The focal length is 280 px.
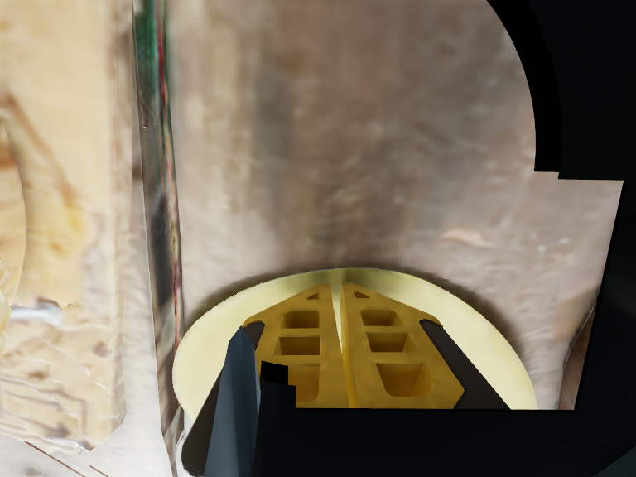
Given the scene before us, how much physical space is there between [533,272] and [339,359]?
88mm

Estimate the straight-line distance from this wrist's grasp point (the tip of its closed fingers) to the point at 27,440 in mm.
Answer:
189

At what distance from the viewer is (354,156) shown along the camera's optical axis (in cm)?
8.8

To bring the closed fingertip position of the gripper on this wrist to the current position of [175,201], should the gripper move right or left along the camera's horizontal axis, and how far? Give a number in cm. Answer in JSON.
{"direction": "left", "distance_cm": 7.0}

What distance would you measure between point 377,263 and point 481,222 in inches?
1.51

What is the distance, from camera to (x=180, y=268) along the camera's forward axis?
14.3 centimetres

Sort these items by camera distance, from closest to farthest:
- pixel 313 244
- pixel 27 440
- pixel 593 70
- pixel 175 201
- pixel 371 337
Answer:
pixel 593 70 → pixel 371 337 → pixel 313 244 → pixel 175 201 → pixel 27 440

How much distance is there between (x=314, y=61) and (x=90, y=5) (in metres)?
0.056

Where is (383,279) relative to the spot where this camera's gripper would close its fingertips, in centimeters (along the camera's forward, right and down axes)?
(-0.1, 1.8, -0.4)

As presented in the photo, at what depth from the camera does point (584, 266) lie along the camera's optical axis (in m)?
0.102

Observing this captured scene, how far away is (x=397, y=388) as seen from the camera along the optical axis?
68 millimetres

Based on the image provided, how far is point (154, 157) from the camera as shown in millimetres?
100

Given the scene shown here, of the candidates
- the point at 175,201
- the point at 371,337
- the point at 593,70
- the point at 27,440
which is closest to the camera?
the point at 593,70

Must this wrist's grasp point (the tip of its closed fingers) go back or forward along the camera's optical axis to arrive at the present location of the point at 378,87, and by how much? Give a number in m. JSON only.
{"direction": "back", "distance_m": 0.028}

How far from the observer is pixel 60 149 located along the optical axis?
8.4cm

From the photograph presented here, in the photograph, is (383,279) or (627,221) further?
(383,279)

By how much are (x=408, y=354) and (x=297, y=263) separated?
0.054 m

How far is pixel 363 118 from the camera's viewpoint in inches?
3.28

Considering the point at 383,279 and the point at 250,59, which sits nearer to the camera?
the point at 250,59

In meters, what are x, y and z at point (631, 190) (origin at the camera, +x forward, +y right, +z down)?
(0.014, 0.015, -0.002)

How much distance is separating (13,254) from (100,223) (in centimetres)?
2.9

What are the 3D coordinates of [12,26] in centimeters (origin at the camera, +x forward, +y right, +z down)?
(7.1, -7.8, -5.4)

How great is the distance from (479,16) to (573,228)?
0.246ft

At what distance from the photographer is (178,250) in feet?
0.449

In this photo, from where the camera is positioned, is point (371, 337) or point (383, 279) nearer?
point (371, 337)

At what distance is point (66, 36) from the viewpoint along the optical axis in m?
0.072

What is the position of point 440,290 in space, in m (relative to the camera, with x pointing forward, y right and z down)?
(0.105, 0.046, 0.019)
